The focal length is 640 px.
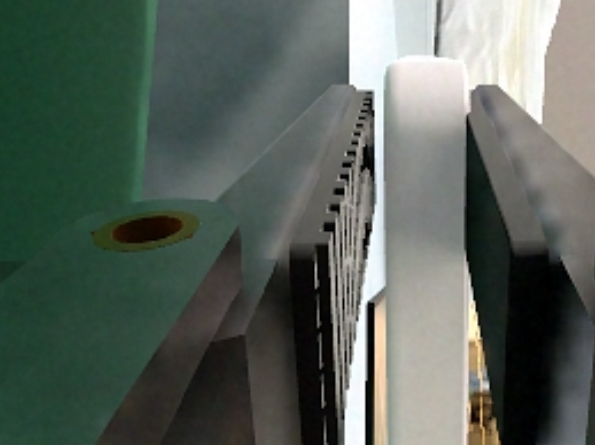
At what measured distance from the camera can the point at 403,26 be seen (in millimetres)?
311

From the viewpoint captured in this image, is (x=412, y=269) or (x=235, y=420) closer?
(x=235, y=420)

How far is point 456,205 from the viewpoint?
90 millimetres

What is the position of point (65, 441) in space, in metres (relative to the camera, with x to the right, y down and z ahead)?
(-0.007, 0.007, 0.025)

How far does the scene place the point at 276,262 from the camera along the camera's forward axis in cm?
4.6

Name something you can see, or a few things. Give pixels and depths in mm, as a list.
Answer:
- phone (442,294): 94 mm

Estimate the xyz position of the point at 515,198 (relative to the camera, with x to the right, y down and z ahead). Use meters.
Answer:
(0.020, -0.002, 0.056)

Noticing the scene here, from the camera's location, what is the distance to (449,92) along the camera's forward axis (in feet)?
0.291

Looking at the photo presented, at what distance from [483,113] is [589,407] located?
0.058 meters

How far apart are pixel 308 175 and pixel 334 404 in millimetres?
22

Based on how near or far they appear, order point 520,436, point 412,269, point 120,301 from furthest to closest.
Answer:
1. point 412,269
2. point 520,436
3. point 120,301

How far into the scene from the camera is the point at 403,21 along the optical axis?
1.007 ft

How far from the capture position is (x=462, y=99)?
0.088m

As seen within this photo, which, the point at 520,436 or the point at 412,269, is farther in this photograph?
the point at 412,269

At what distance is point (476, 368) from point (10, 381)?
0.202 meters

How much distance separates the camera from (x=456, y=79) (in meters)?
0.090

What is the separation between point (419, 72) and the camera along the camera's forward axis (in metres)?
0.092
